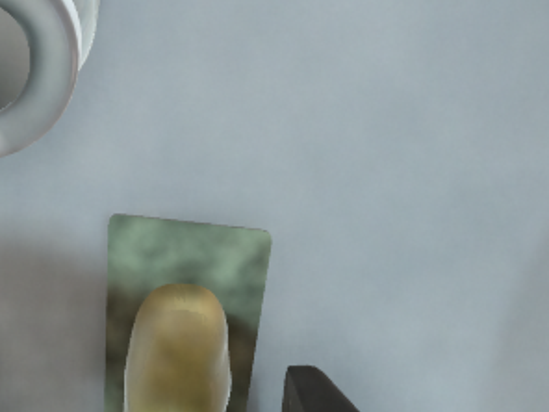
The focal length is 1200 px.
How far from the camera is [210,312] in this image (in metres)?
0.118

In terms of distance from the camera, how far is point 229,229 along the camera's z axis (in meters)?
0.119

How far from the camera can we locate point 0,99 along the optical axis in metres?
0.078

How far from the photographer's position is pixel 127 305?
121 millimetres

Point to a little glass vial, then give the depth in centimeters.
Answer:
(15, 36), 7.7 centimeters

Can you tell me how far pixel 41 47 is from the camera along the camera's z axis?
7.7 cm

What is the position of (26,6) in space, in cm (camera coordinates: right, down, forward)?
(-1.6, -1.3, 7.5)

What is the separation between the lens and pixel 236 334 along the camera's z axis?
123mm

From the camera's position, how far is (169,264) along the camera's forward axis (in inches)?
4.71

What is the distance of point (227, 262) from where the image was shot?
0.120m
